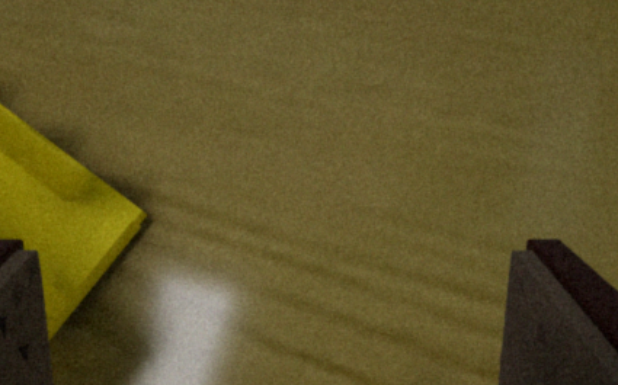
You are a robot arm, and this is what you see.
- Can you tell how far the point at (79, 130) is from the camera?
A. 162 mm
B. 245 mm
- B
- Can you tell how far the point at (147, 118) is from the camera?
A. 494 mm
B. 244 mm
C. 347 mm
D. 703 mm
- B
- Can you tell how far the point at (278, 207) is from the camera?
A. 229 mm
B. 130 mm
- A
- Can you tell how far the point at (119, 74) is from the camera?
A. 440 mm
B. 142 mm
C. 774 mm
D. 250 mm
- D
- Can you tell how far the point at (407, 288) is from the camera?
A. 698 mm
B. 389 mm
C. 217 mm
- C
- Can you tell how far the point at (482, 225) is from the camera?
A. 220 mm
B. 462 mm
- A
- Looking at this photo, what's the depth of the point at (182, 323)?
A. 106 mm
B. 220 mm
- B
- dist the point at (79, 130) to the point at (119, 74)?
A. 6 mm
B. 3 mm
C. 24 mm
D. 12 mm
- C
